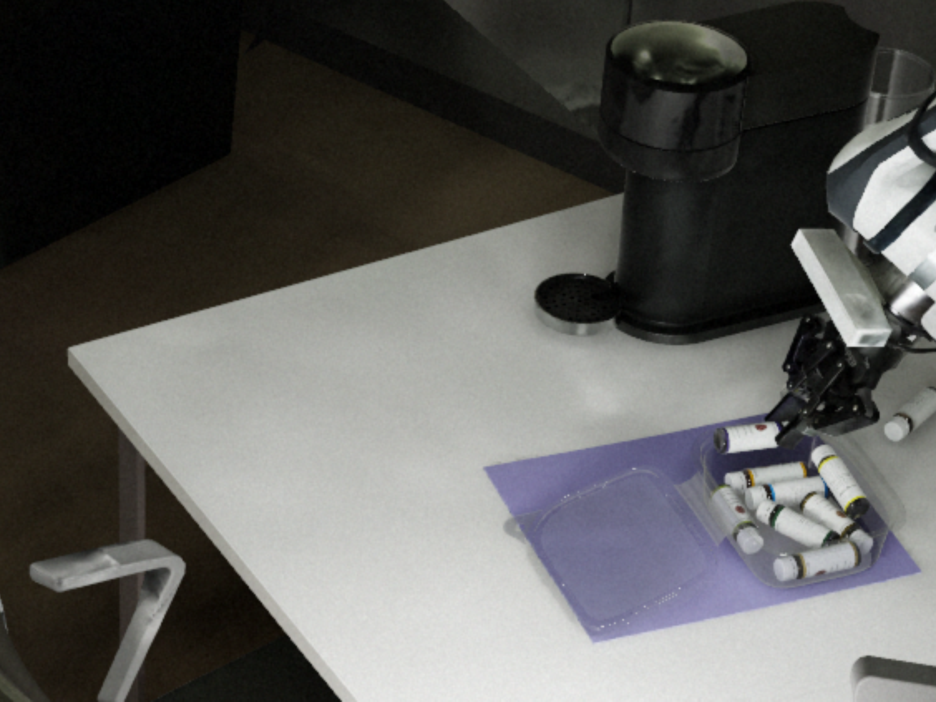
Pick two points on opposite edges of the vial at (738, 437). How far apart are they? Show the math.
Physical size ~ 5.9 cm
Edge pixels: (713, 441), (778, 433)
Apparent size = sqrt((778 - 713)**2 + (441 - 433)**2) = 65 px
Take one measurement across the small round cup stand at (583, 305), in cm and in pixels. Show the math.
Physical size ~ 8.9 cm
Edge pixels: (534, 298), (623, 311)
Apparent size = sqrt((623 - 534)**2 + (311 - 298)**2) = 90 px
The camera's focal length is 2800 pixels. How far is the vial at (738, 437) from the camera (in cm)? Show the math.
Distance = focal length * physical size / apparent size = 2800 * 5.9 / 65 = 254.2 cm
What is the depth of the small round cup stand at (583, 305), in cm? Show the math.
Distance = focal length * physical size / apparent size = 2800 * 8.9 / 90 = 276.9 cm
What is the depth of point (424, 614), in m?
2.427
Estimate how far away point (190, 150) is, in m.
4.266
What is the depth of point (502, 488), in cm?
257.6
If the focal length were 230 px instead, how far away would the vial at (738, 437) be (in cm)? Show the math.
Distance = focal length * physical size / apparent size = 230 * 5.9 / 65 = 20.9 cm
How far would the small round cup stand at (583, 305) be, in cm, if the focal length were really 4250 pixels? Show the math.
Distance = focal length * physical size / apparent size = 4250 * 8.9 / 90 = 420.3 cm
